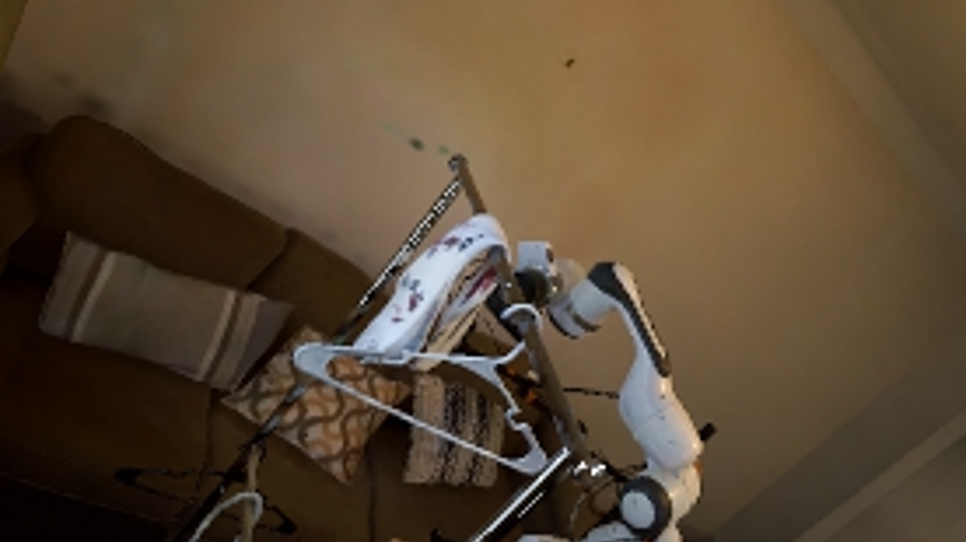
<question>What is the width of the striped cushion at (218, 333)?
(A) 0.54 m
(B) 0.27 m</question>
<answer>B</answer>
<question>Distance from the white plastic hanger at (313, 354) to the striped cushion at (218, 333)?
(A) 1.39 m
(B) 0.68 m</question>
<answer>A</answer>
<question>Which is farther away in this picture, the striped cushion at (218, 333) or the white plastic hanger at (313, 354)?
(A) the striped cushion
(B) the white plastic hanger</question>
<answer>A</answer>
